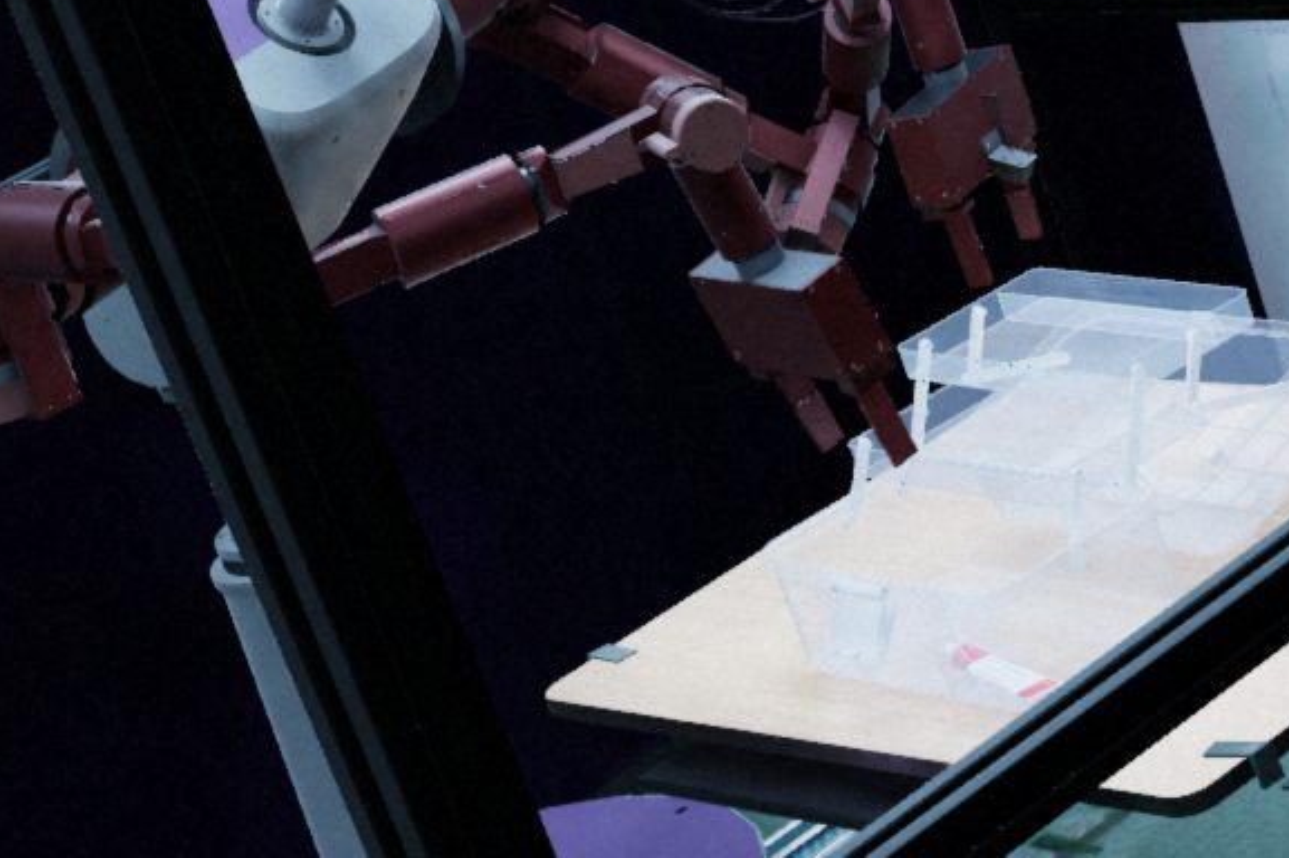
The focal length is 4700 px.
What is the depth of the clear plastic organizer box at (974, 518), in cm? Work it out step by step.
Real size ≈ 43.9 cm
Endpoints: (802, 644), (1253, 316)
Size in pixels = sqrt((1253 - 802)^2 + (644 - 316)^2) = 558 px
Distance from the camera = focal length * real size / size in pixels = 4700 * 43.9 / 558 = 369.8 cm
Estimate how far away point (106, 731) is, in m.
4.780
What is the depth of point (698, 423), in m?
5.261
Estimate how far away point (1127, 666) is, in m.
2.379
